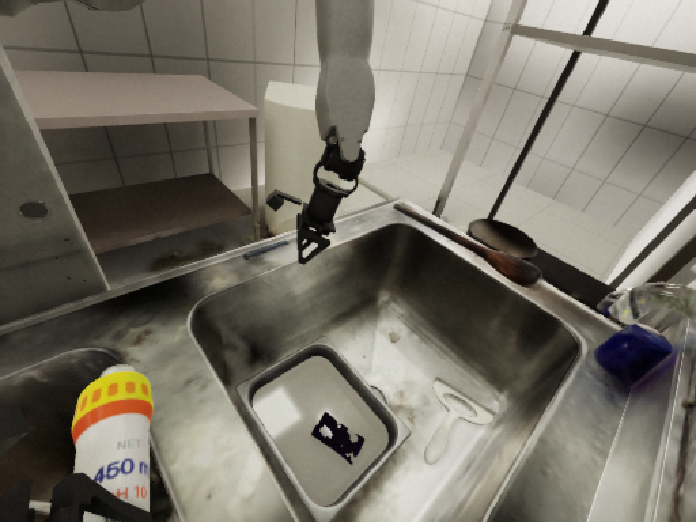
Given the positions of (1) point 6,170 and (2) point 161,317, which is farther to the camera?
(2) point 161,317

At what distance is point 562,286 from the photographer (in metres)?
1.39

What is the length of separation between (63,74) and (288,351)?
1.79 m

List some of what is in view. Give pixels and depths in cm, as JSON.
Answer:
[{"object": "blue beaker", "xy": [630, 358], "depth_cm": 52.5}, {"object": "wooden spoon", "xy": [502, 260], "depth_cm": 78.2}, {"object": "white squeegee", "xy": [434, 445], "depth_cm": 71.5}, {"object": "rectangular tray", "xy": [290, 408], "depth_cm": 71.4}]

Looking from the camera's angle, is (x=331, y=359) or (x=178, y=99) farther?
(x=178, y=99)

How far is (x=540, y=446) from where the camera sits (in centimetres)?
45.3

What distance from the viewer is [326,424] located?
27.70 inches

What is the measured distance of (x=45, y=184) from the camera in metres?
0.38

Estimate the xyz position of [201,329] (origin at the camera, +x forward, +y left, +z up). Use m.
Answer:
(0.586, 0.280, -0.132)

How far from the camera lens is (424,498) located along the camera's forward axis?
2.098 feet

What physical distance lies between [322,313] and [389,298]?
0.886 ft

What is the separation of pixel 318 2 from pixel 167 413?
2.237 ft

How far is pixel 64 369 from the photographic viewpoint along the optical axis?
45.6 cm

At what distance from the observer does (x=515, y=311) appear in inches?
29.14

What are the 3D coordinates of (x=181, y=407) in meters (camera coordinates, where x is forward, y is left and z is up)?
(0.416, 0.227, -0.199)

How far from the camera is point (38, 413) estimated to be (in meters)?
0.47

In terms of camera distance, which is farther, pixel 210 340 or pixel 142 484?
pixel 210 340

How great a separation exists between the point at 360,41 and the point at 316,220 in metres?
0.31
